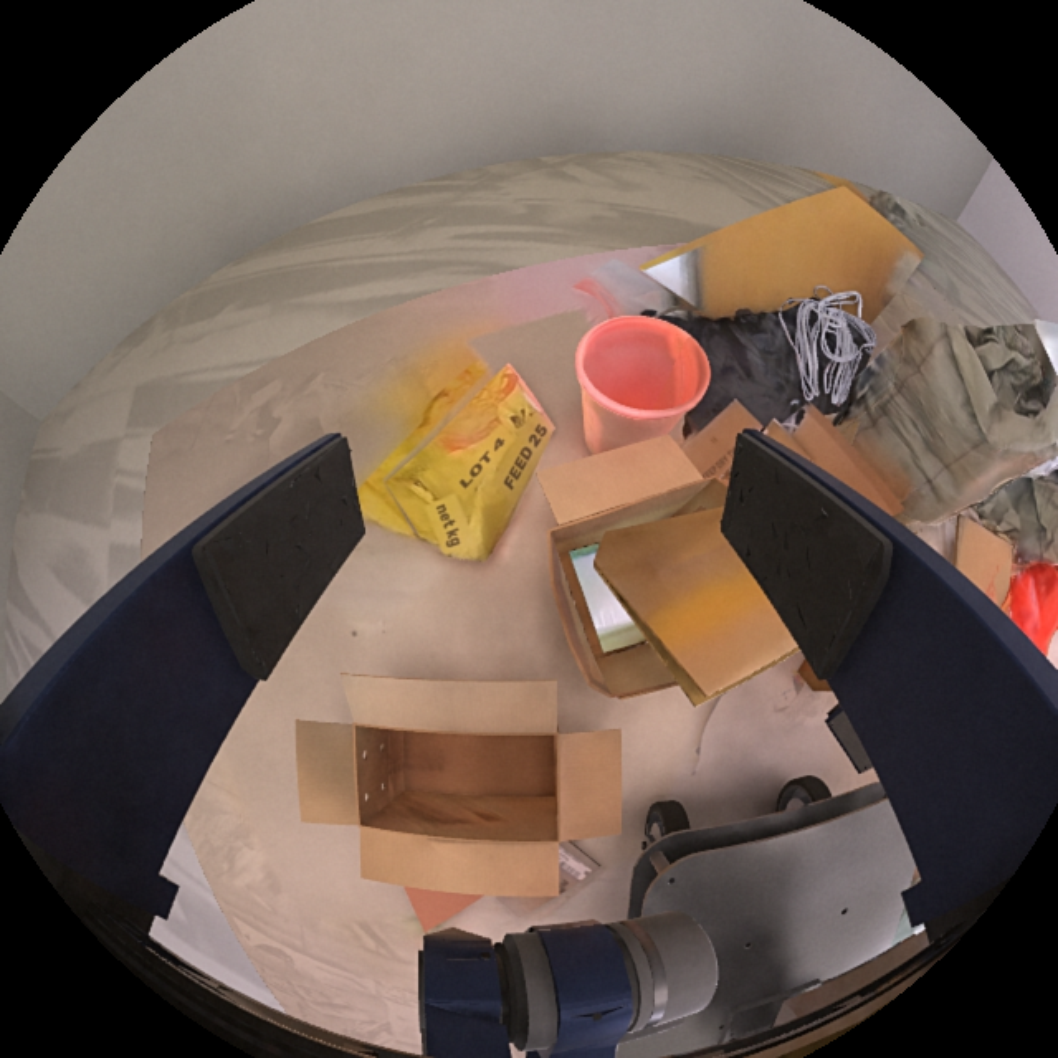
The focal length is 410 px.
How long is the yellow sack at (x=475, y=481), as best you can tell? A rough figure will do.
about 41 cm
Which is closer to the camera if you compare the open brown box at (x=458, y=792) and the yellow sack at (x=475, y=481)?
the open brown box
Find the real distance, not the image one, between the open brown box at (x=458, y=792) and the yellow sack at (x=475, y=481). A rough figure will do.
about 67 cm
